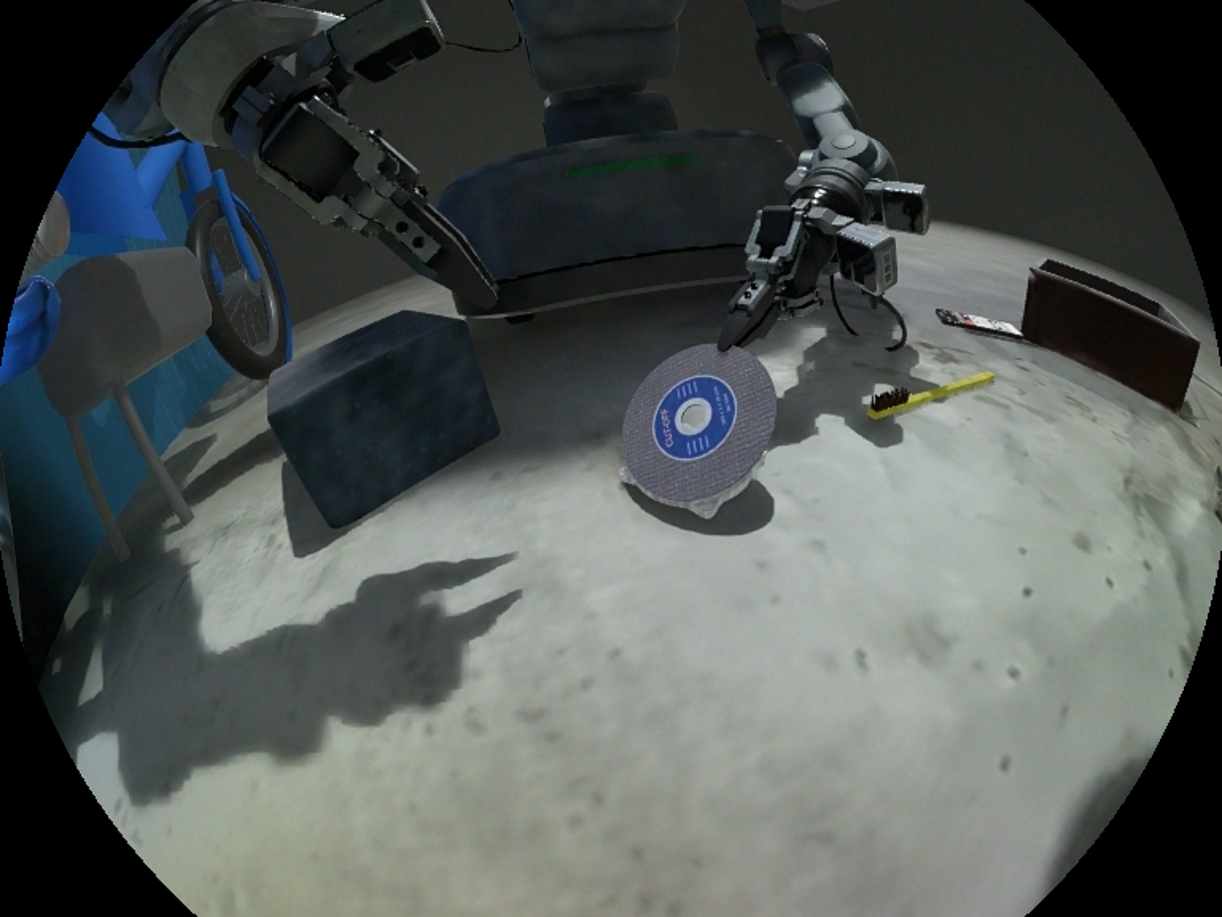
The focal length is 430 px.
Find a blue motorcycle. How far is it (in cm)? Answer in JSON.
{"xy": [169, 295], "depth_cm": 35.8}
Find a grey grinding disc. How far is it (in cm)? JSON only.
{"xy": [712, 467], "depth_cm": 23.2}
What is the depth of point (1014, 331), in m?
0.39
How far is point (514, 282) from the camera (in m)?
0.50
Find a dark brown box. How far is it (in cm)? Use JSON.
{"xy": [1058, 295], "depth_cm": 31.5}
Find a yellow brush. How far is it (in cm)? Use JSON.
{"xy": [887, 406], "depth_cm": 29.5}
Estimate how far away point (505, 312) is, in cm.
52.4
